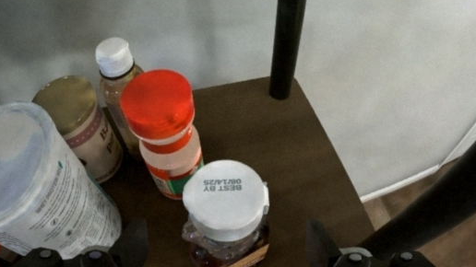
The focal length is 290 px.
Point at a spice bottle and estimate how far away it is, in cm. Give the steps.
Pixel: (181, 164)
Edge pixels: (147, 167), (200, 149)
Span in the image = sqrt((200 - 147)^2 + (167 - 149)^2) = 56 px
True span: about 4.8 cm
Distance from the camera = focal length * true span / span in the image = 290 * 4.8 / 56 = 24.9 cm
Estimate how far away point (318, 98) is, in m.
0.637
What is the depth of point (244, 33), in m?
0.468
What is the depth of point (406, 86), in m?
0.699
